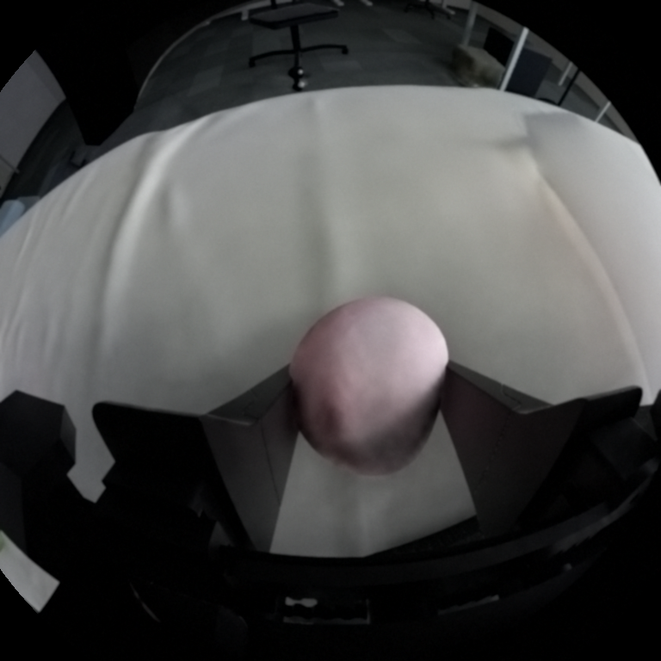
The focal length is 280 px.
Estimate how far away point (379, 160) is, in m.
0.181
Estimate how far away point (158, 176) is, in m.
0.192
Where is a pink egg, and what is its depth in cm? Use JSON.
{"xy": [384, 406], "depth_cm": 7.7}
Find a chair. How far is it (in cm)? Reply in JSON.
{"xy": [273, 21], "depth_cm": 84.2}
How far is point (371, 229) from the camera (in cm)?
16.7
